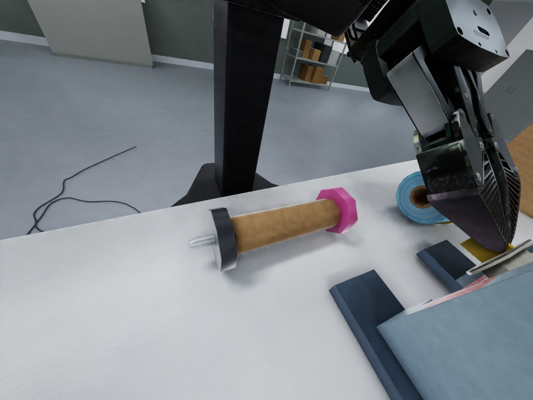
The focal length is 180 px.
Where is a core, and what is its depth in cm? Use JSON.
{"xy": [248, 232], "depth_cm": 14.4}
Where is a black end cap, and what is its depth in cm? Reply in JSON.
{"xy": [219, 231], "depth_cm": 12.5}
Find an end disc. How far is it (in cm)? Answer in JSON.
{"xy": [348, 215], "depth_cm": 17.8}
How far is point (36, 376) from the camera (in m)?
0.097
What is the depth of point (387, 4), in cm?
14.8
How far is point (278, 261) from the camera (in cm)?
17.1
